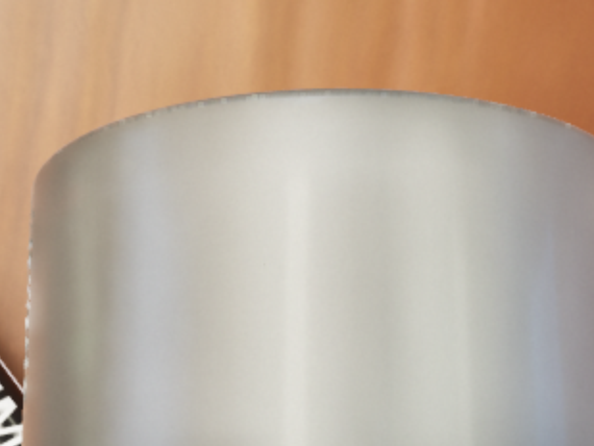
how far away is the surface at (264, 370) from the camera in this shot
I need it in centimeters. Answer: ~17.1cm
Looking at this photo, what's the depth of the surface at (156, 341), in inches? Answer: ~7.0in
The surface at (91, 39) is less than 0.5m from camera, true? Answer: yep
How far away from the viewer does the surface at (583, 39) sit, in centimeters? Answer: ~31.6cm
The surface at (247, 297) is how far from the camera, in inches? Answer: ~6.9in
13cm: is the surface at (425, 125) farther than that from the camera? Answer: yep
